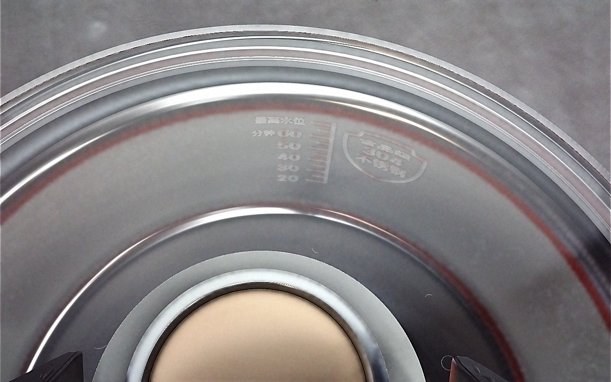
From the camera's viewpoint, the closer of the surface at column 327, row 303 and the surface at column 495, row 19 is the surface at column 327, row 303.
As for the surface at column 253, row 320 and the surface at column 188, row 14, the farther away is the surface at column 188, row 14.
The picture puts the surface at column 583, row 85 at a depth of 37.0 centimeters.
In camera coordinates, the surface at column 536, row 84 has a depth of 36.9 centimeters.
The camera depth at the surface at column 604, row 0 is 39.5 centimeters.
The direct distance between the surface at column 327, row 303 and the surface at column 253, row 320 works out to 1.3 centimeters.
